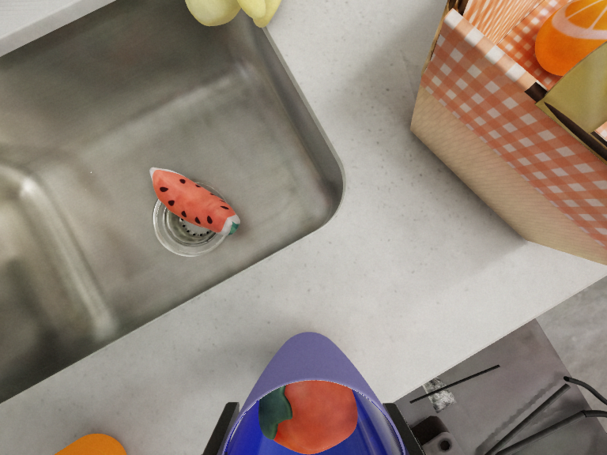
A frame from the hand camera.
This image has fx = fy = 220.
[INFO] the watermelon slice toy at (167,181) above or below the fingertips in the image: above
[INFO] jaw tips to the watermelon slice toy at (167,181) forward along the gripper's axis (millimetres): 147
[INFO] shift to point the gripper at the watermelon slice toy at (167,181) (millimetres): 180 to the left, 172 up
